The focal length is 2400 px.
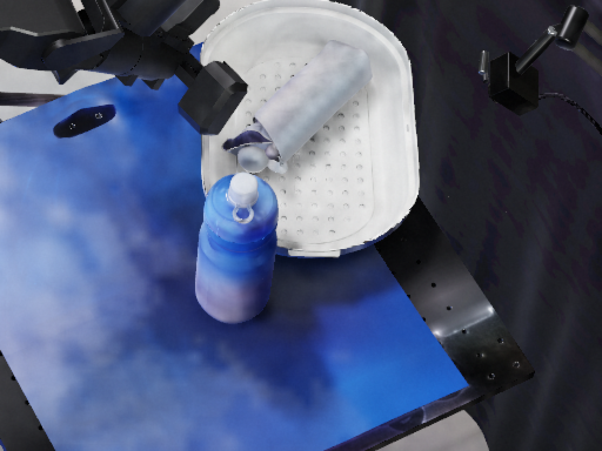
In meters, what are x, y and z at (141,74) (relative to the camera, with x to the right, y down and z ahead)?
(-0.147, -0.140, 2.217)

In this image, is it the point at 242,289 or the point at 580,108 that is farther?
the point at 242,289

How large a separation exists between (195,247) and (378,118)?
0.251 metres

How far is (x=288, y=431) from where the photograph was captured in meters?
2.304

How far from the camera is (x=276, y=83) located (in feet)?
8.261

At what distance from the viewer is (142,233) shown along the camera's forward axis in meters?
2.410

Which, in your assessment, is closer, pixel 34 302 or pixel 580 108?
pixel 580 108

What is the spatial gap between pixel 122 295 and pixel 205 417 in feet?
0.515

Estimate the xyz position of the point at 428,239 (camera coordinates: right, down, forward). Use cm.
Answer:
(12.9, 1.4, 243.6)

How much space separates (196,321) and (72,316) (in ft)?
0.401

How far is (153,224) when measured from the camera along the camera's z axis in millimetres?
2416

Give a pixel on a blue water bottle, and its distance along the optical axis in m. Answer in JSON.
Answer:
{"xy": [223, 268], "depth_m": 2.260}

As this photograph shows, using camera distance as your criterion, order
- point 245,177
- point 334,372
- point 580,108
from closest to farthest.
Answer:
point 580,108
point 245,177
point 334,372

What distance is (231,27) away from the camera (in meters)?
2.505

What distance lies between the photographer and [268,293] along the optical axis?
2339mm

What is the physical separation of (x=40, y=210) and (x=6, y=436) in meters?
0.255

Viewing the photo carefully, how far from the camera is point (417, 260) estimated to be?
242.2cm

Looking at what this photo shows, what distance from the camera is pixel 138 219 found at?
2418 millimetres
